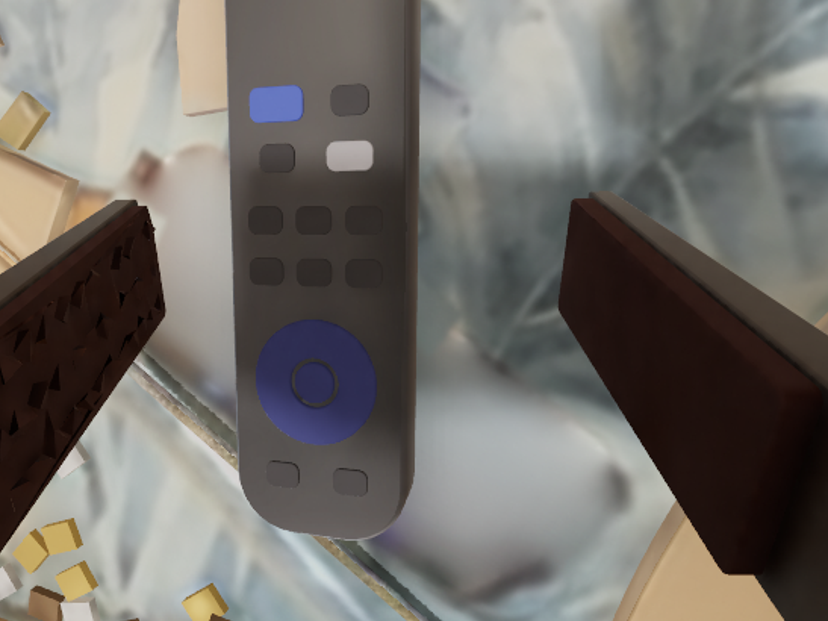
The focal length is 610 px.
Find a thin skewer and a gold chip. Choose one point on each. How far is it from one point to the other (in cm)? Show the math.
Thin skewer: pixel (365, 570), depth ≈ 15.5 cm
Gold chip: pixel (18, 123), depth ≈ 16.8 cm
Difference across the image ≈ 15.2 cm
Depth difference = 16.8 - 15.5 = 1.3 cm
Straight-line distance = √(difference across the image² + depth difference²) = √(15.2² + 1.3²) = 15.3 cm
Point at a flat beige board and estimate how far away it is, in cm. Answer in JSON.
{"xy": [24, 209], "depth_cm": 16.8}
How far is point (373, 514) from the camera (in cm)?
13.4
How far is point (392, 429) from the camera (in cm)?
13.1
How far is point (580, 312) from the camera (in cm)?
9.0
